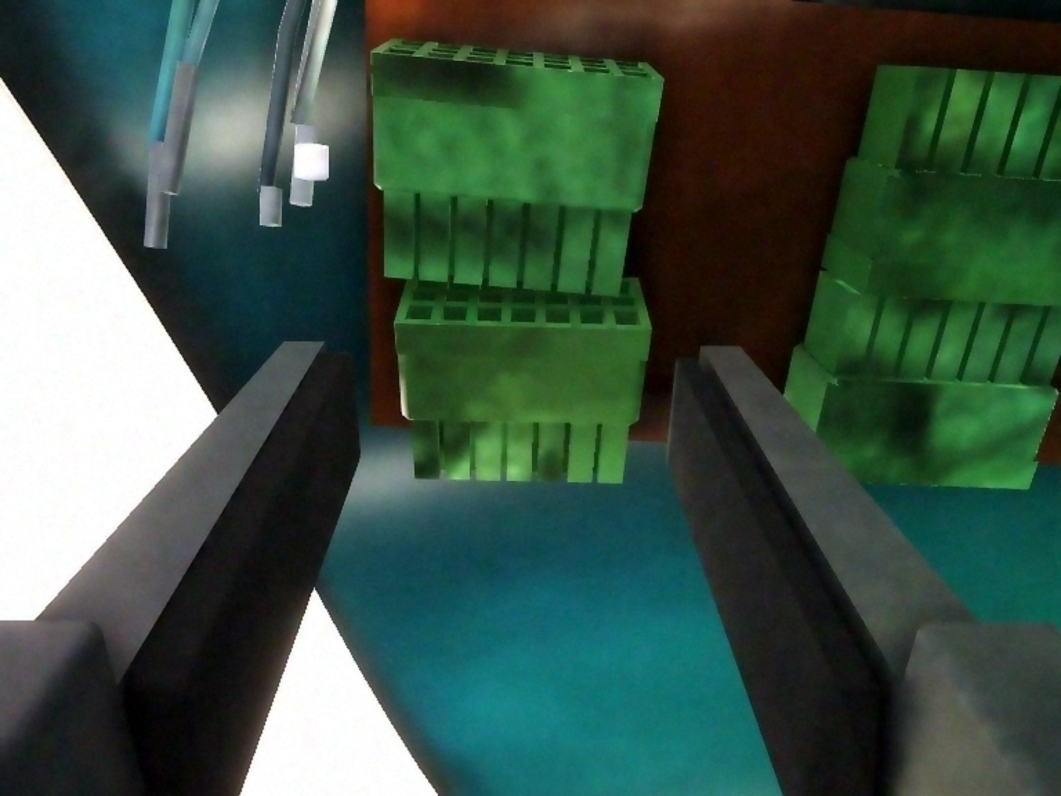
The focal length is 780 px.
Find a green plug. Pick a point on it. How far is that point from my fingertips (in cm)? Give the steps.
Where the fingertips would meet: pixel (513, 406), depth ≈ 8.2 cm
Green plug: pixel (507, 184), depth ≈ 7.2 cm
Forward = object depth - fingertip depth = 7.2 - 8.2 = -1.0 cm
Right of the fingertips ≈ 0.0 cm
Down from the fingertips ≈ -2.1 cm
Distance = √(forward² + right² + down²) = √((-1.0)² + 0.0² + (-2.1)²) = 2.3 cm
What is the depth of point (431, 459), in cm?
8.8
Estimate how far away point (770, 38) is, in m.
0.079
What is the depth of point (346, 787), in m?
0.140
